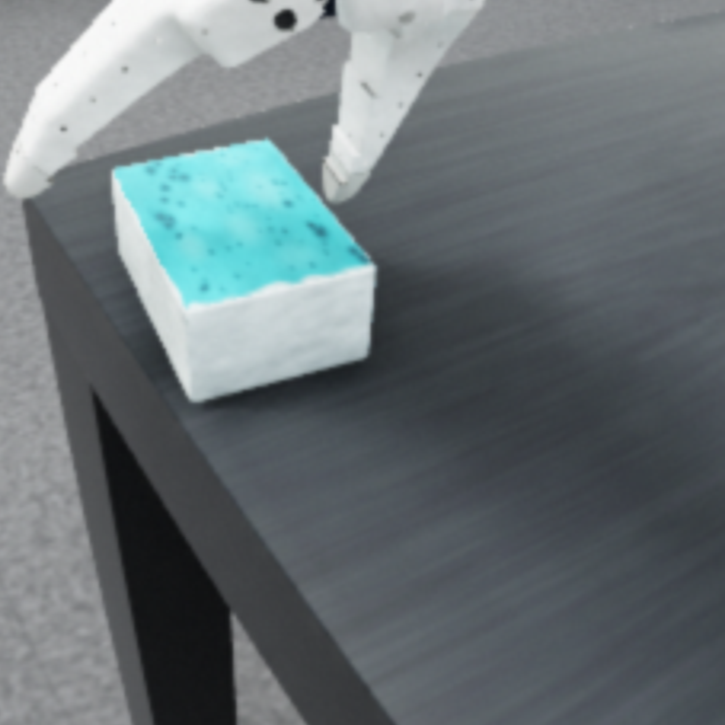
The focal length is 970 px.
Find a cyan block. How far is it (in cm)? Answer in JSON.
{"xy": [202, 237], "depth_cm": 24.2}
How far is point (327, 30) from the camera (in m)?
1.609
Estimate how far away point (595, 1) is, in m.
1.781
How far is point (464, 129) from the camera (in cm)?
35.4
